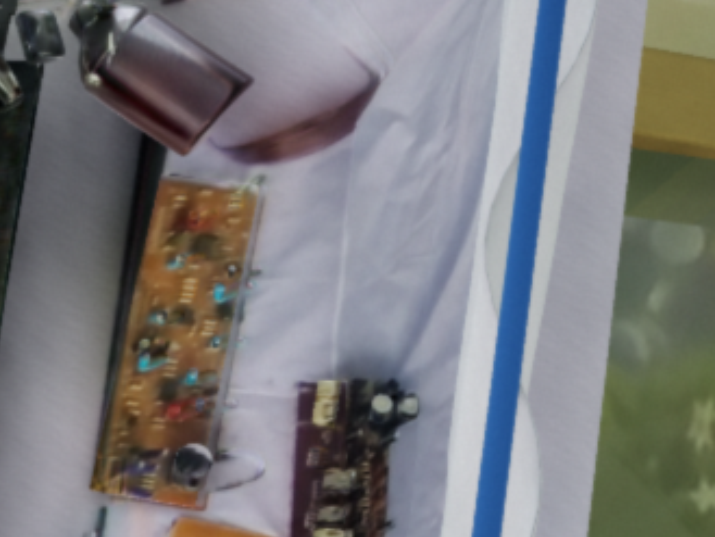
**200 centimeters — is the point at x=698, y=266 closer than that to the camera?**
no

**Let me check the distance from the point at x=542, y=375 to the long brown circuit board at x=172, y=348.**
21 centimeters

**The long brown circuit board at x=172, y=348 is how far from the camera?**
250 centimeters

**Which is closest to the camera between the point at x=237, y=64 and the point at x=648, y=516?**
the point at x=237, y=64

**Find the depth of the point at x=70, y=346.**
251 centimeters

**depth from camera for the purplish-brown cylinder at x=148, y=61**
251 centimeters

